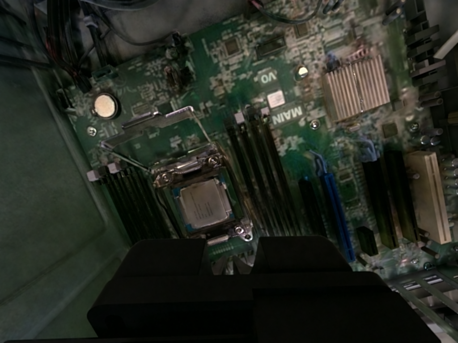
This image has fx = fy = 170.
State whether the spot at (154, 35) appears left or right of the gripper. Left.
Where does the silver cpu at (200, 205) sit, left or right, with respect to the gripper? Left.
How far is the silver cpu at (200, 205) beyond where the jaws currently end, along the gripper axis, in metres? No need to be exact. About 0.03 m.
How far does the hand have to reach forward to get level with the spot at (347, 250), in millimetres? About 11 mm.
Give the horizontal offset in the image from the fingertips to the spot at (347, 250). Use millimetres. 112 mm right.
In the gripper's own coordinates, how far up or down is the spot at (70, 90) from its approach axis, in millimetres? 133 mm up.
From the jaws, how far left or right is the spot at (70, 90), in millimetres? 143 mm left.
